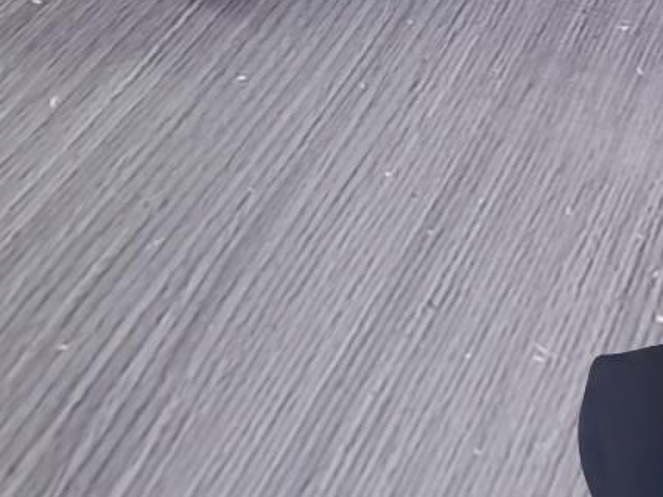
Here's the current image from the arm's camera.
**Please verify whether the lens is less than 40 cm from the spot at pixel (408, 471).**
yep

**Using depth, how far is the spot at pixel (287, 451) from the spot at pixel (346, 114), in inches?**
4.0

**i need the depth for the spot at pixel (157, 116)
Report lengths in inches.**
10.4

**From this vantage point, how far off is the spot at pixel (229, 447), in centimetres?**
21.3

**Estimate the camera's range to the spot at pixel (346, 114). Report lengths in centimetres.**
27.0

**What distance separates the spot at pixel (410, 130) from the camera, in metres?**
0.268

